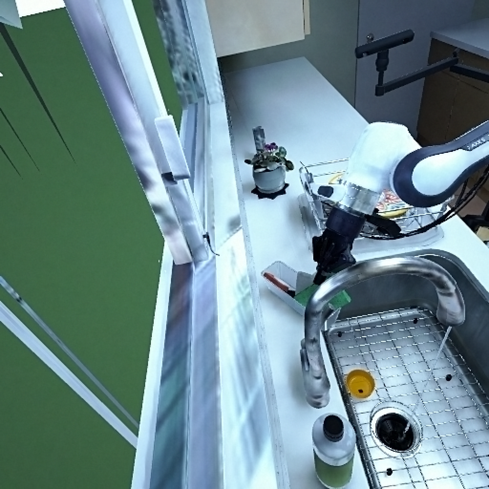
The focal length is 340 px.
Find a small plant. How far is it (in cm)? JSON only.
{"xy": [271, 181], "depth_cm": 124.9}
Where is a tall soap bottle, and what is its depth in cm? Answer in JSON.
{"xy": [332, 476], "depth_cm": 53.8}
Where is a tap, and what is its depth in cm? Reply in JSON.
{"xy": [401, 265], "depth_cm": 45.6}
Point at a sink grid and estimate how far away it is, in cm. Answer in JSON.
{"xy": [448, 378], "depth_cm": 90.9}
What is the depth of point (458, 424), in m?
0.842
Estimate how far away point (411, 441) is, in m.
0.850
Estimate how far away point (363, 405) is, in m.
0.915
